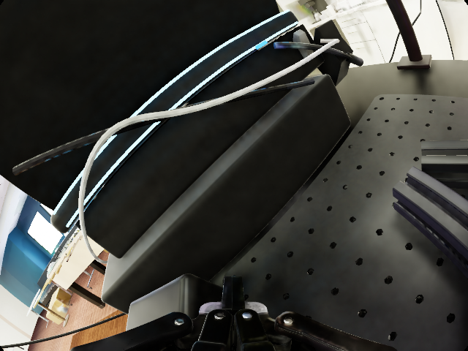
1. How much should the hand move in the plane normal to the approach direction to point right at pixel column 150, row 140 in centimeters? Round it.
8 centimeters left, then 11 centimeters up.
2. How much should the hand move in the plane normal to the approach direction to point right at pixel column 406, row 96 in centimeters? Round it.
22 centimeters right, then 17 centimeters up.
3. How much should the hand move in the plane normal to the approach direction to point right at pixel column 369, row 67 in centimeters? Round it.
28 centimeters right, then 29 centimeters up.
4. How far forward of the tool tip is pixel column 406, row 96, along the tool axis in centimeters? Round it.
~5 centimeters.
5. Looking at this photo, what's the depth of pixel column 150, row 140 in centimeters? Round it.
~17 centimeters.
